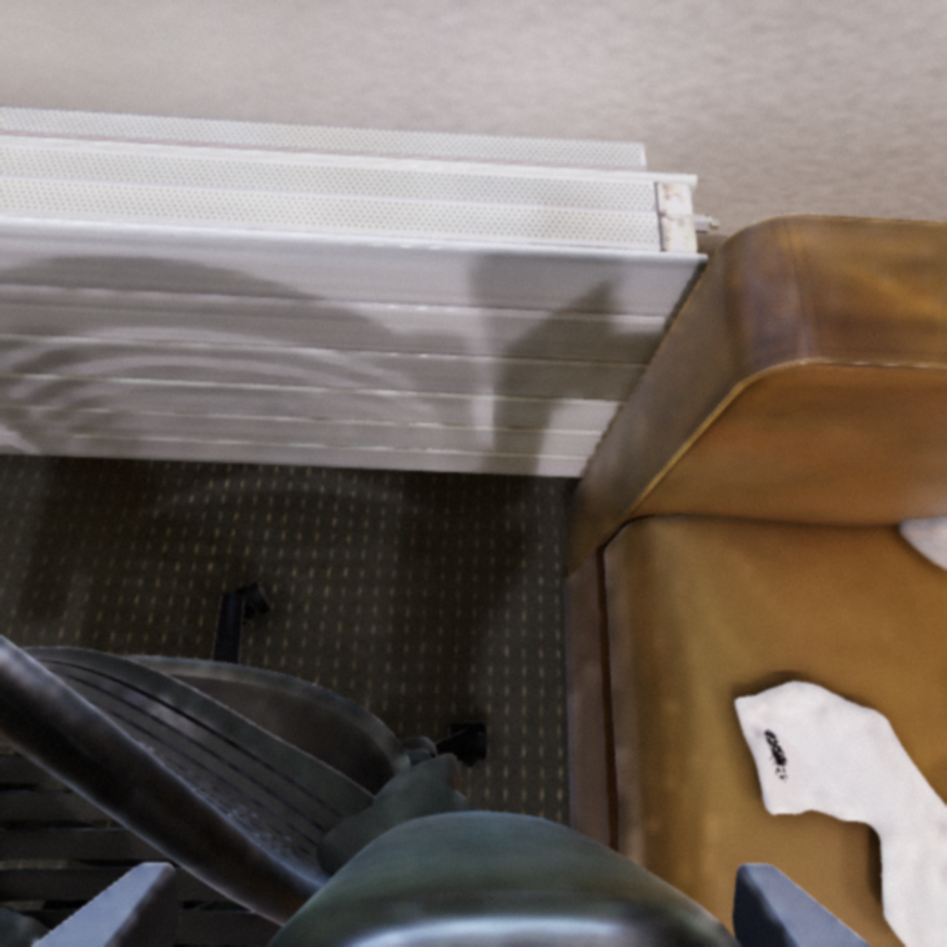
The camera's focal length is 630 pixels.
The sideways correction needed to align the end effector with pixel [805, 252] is 19.9 centimeters to the right.
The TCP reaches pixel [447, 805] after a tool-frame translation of 0.8 centimeters to the left, 11.1 centimeters down and 15.5 centimeters forward.
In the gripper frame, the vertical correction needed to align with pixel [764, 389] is 4.7 centimeters up.
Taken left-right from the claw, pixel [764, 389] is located 17.4 centimeters to the right.
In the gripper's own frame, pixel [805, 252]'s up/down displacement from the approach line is 12.7 centimeters up.
